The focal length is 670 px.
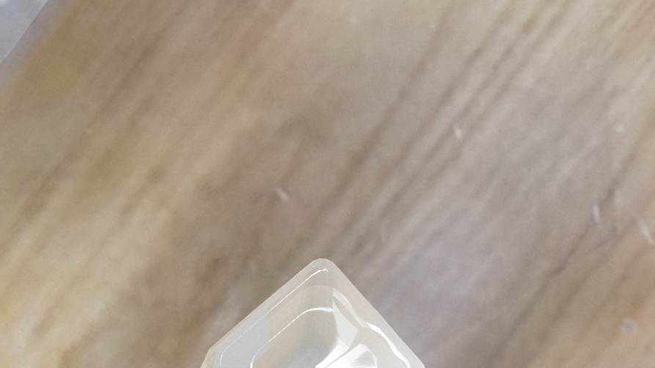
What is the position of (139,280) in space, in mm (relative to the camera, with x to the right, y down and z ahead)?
(-54, 28, 191)

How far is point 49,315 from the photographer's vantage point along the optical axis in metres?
0.192

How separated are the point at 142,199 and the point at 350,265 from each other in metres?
0.063

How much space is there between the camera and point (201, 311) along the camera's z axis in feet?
0.629

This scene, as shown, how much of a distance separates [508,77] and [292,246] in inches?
3.05

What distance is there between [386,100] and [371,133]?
10 mm

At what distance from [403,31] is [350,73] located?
0.019m

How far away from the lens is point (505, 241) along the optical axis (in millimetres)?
190

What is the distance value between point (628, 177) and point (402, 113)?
0.066m

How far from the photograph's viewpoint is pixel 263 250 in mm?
191

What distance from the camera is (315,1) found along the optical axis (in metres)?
0.189

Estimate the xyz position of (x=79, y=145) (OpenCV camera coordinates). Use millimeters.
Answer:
(-72, -11, 190)

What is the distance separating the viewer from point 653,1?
7.40 inches

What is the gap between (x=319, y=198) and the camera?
0.624ft

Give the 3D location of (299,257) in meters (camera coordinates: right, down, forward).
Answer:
(-0.008, 0.021, 0.191)

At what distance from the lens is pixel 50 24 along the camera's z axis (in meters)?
0.189

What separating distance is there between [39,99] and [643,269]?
0.179 metres

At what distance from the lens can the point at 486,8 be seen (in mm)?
188
